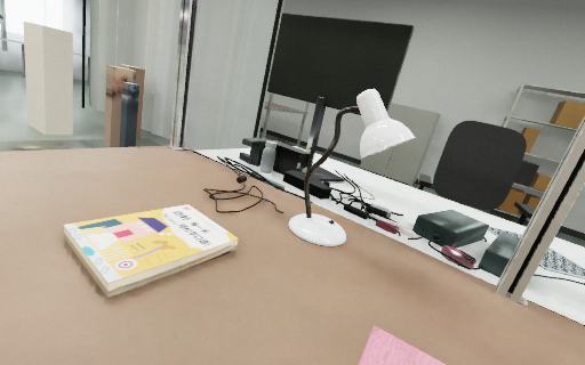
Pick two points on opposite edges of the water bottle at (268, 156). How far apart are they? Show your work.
Real span ~ 12.1 cm
Endpoints: (265, 173), (271, 141)
Span in the image = sqrt((271 - 265)**2 + (173 - 141)**2) = 33 px
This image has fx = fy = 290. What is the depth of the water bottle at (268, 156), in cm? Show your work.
Distance = focal length * real span / span in the image = 290 * 12.1 / 33 = 106.3 cm
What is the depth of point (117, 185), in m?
0.723
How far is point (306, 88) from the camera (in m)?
1.158
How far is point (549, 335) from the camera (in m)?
0.535
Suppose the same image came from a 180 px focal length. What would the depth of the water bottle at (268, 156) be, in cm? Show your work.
Distance = focal length * real span / span in the image = 180 * 12.1 / 33 = 66.0 cm
